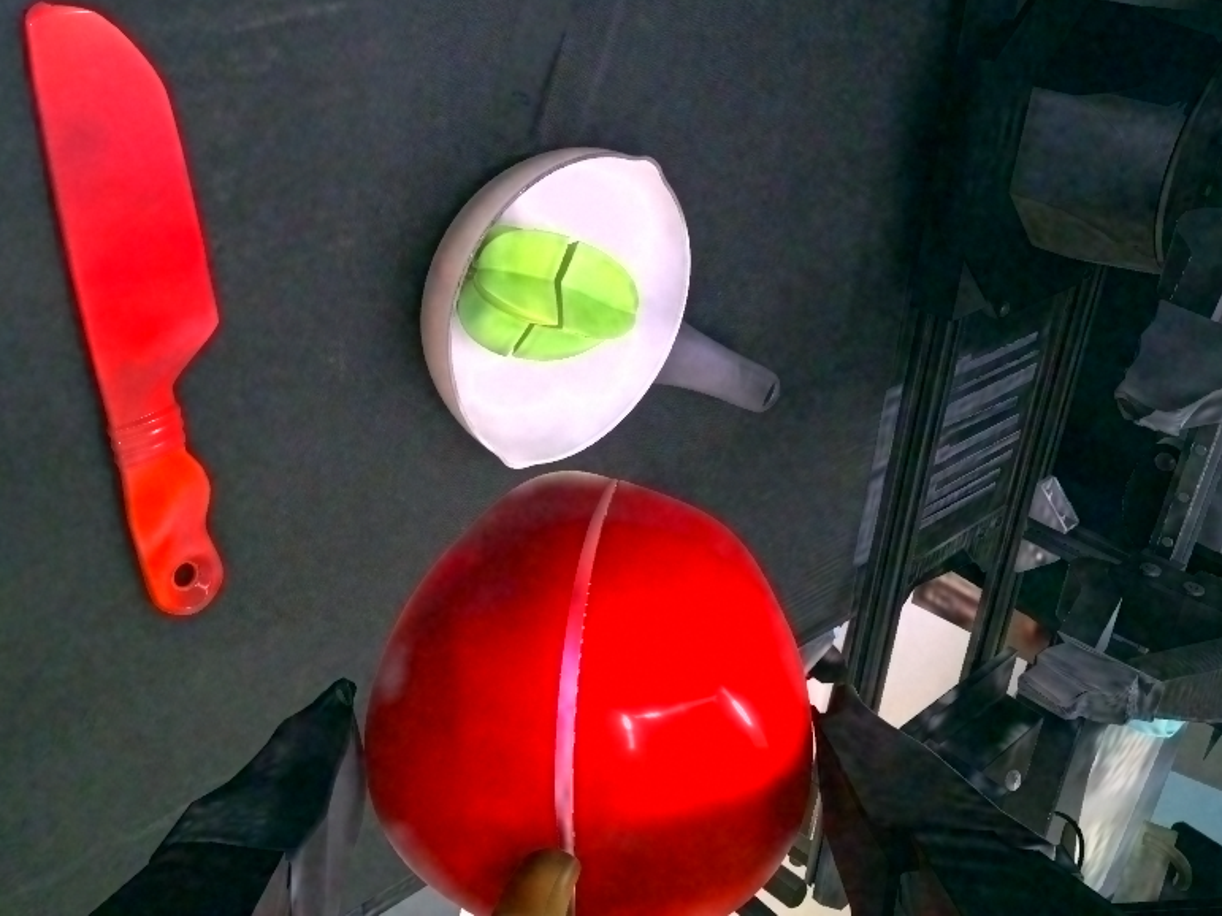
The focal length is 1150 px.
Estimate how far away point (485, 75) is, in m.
0.395
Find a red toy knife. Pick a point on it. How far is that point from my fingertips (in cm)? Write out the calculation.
Where the fingertips would meet: at (580, 711), depth ≈ 14.1 cm
Red toy knife: at (132, 236), depth ≈ 33.2 cm
Forward = object depth - fingertip depth = 33.2 - 14.1 = 19.1 cm
Right of the fingertips ≈ -12.3 cm
Down from the fingertips ≈ -8.7 cm
Distance = √(forward² + right² + down²) = √(19.1² + (-12.3)² + (-8.7)²) = 24.3 cm
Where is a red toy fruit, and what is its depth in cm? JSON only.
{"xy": [715, 751], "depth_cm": 11.7}
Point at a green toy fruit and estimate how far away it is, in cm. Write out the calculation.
Pixel: (595, 297)
Edge pixels: (561, 359), (614, 259)
Size in the image = √((614 - 561)² + (359 - 259)²) = 113 px
Physical size ≈ 4.4 cm
Depth = focal length · physical size / size in the image = 1150 · 4.4 / 113 = 44.8 cm
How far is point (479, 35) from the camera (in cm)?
38.7
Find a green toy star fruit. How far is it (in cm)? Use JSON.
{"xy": [520, 273], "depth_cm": 39.9}
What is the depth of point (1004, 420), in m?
0.787
